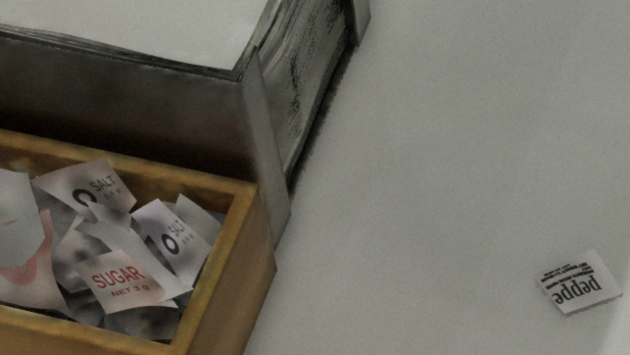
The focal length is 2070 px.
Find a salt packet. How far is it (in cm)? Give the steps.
Pixel: (168, 228)
Edge pixels: (160, 250), (191, 228)
Size in pixels = √((191 - 160)² + (250 - 228)²) = 38 px
Real size ≈ 1.6 cm
Distance from the camera = focal length · real size / size in pixels = 2070 · 1.6 / 38 = 87.2 cm
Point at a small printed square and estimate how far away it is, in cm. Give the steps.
Pixel: (588, 278)
Edge pixels: (549, 295), (609, 271)
Size in pixels = √((609 - 549)² + (295 - 271)²) = 65 px
Real size ≈ 2.8 cm
Distance from the camera = focal length · real size / size in pixels = 2070 · 2.8 / 65 = 89.2 cm
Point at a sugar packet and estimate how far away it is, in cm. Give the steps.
Pixel: (133, 286)
Edge pixels: (101, 304), (145, 271)
Size in pixels = √((145 - 101)² + (304 - 271)²) = 55 px
Real size ≈ 2.2 cm
Distance from the camera = focal length · real size / size in pixels = 2070 · 2.2 / 55 = 82.8 cm
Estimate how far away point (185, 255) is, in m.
0.823
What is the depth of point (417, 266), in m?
0.882
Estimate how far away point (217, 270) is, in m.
0.816
